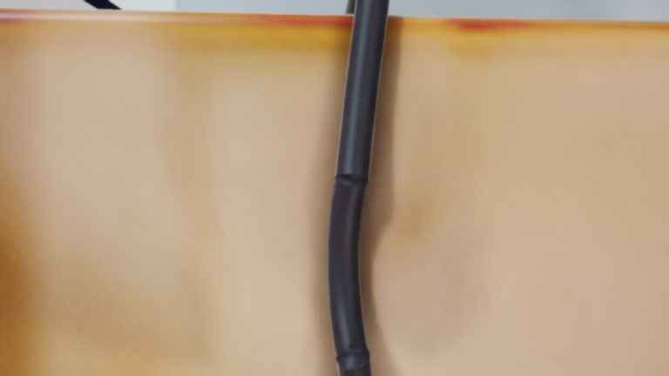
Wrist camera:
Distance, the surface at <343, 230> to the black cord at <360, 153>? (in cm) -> about 1.4 centimeters
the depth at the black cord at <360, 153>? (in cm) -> about 9.2 centimeters
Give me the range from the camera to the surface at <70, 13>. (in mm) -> about 101 millimeters
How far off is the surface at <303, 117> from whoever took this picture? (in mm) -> about 101 millimeters
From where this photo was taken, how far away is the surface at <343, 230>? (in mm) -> about 95 millimeters
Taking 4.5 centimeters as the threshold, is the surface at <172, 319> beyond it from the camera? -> yep
